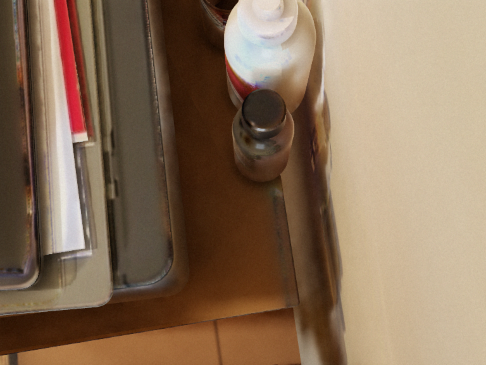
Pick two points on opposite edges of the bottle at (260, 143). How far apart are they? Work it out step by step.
True size ≈ 4.3 cm
Opposite edges: (233, 143), (290, 145)
Apparent size = √((290 - 233)² + (145 - 143)²) = 57 px
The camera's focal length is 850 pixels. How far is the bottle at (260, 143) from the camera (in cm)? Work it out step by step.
Distance = focal length × true size / apparent size = 850 × 4.3 / 57 = 64.1 cm
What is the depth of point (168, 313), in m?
0.712
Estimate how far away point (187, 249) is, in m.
0.721
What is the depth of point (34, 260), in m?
0.536
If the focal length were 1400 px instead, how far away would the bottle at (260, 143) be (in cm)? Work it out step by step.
Distance = focal length × true size / apparent size = 1400 × 4.3 / 57 = 105.6 cm
